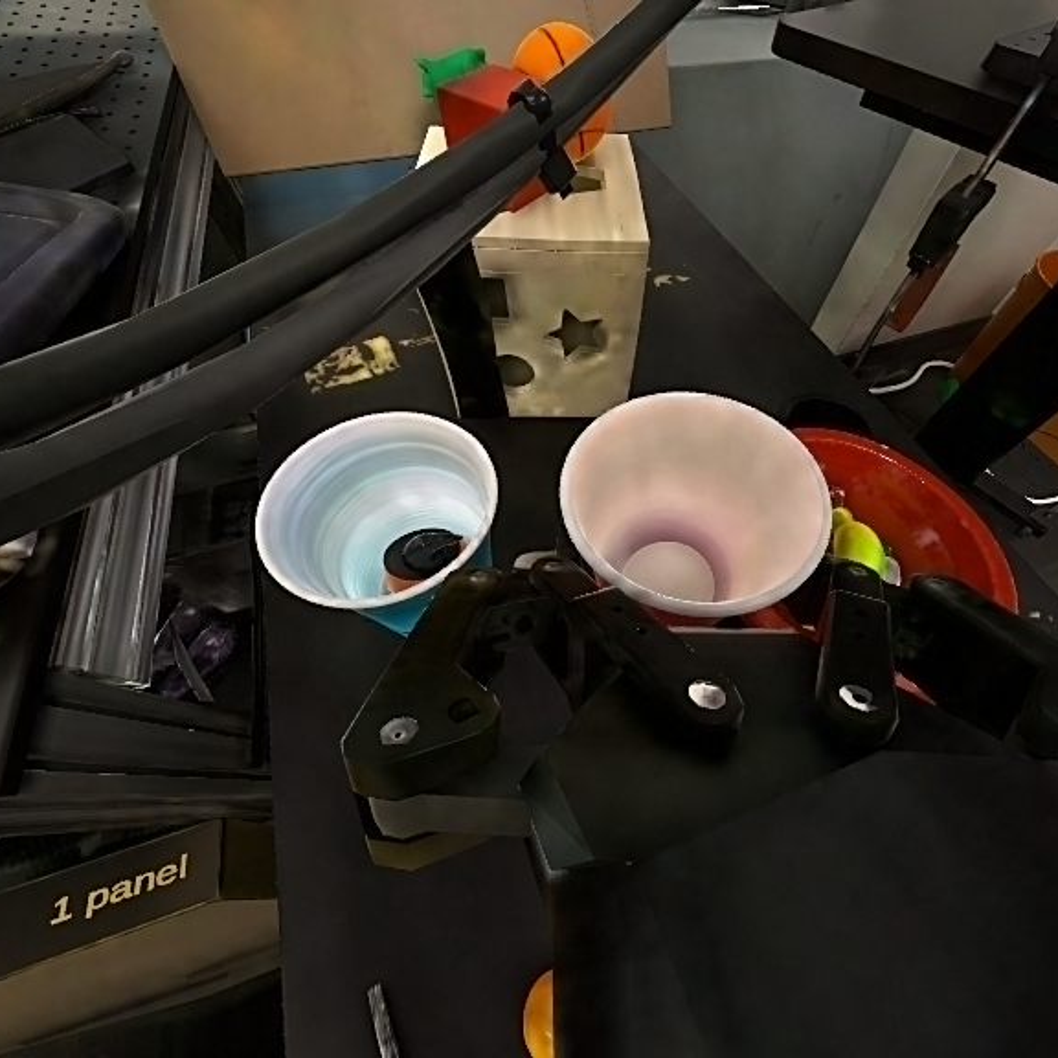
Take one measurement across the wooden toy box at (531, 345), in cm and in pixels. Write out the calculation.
Real size ~ 13.6 cm
Edges: (437, 343), (635, 349)
Size in the image = sqrt((635 - 437)**2 + (349 - 343)**2) = 198 px
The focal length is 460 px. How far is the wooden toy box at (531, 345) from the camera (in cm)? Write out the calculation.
Distance = focal length * real size / size in the image = 460 * 13.6 / 198 = 31.6 cm
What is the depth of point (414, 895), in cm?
21.9
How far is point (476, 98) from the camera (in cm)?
23.3
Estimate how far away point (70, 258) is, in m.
0.261
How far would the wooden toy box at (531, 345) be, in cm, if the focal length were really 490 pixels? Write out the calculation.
Distance = focal length * real size / size in the image = 490 * 13.6 / 198 = 33.7 cm
